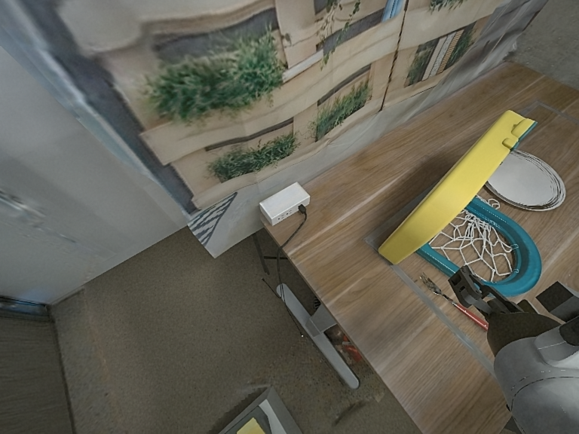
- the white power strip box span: 14 centimetres
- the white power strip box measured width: 8 centimetres
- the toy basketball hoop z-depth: 49 centimetres
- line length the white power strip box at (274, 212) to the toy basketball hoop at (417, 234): 37 centimetres
